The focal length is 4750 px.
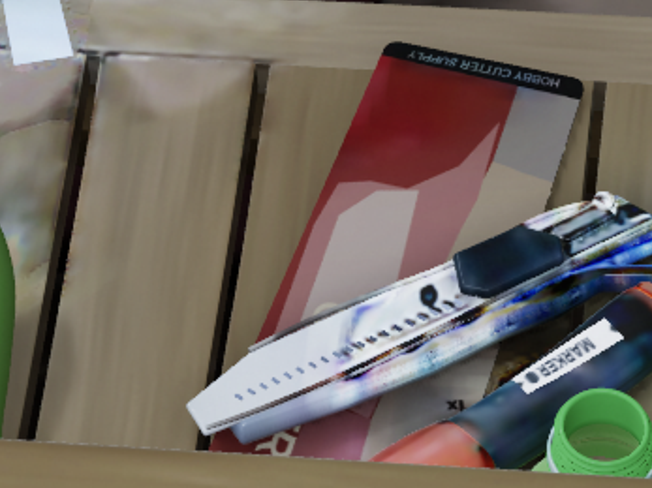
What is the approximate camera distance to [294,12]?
1420 mm

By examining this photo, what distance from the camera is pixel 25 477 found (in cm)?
80.4

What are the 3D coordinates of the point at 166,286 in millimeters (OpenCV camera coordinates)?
(-46, 12, 1366)

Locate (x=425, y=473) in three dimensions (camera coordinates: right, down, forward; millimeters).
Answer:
(17, 39, 800)

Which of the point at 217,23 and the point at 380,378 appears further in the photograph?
the point at 217,23

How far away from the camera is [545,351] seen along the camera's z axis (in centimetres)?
134.6

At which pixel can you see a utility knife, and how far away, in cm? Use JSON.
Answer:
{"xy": [378, 338], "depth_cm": 133.4}

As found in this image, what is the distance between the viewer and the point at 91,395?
1.346 metres

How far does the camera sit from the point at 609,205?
4.442 ft

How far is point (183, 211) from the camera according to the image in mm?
1381

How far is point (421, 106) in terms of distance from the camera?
139.5cm

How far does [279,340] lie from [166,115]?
0.098 meters

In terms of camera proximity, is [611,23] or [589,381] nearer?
[589,381]

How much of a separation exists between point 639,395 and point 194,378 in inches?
4.96

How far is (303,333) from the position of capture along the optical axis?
4.386 ft

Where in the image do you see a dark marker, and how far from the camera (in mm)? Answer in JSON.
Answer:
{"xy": [515, 432], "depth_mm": 1309}

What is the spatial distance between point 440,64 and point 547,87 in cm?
3.3

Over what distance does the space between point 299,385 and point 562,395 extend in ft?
0.242
